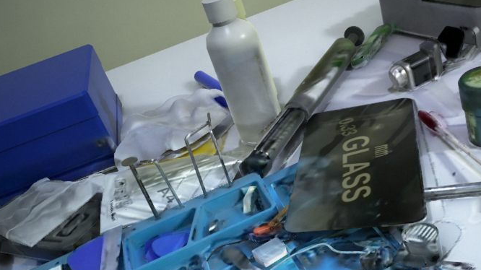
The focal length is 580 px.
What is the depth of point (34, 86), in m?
0.45
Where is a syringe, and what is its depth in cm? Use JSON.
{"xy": [321, 76], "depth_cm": 42.9}
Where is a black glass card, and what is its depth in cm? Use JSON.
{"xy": [353, 175], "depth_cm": 32.7}
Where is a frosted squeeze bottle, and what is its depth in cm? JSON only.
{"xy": [237, 59], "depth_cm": 37.0}
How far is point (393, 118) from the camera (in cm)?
38.0
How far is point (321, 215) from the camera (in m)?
0.30
